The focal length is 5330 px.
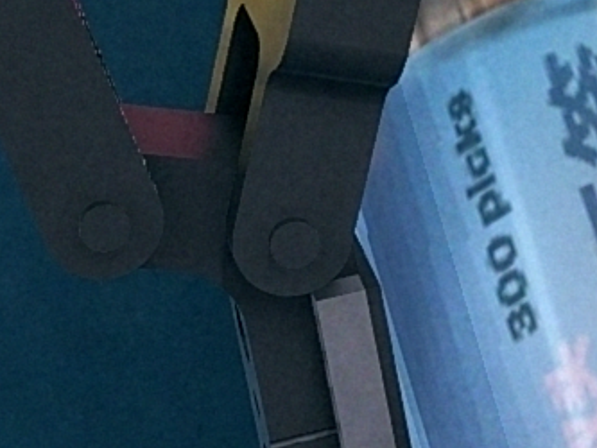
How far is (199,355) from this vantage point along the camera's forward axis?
0.635 m

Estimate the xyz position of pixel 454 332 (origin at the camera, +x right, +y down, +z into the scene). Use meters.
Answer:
(0.015, 0.011, 0.528)

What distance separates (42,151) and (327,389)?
4.1 cm

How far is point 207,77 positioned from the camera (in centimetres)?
65.6

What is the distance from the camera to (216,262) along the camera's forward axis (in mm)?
528

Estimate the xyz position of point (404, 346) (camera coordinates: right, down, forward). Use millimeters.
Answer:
(11, 12, 538)

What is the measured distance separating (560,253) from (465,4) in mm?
32

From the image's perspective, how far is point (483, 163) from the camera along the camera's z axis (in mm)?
532

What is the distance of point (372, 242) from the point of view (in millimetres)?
545

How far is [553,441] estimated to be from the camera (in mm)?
515

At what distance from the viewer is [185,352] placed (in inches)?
25.01

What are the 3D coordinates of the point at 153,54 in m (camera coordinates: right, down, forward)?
(-0.018, -0.021, 0.658)

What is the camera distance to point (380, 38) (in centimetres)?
51.2

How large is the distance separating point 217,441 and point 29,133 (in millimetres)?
120

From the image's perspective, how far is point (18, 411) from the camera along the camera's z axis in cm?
63.2

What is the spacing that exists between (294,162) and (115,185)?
18mm
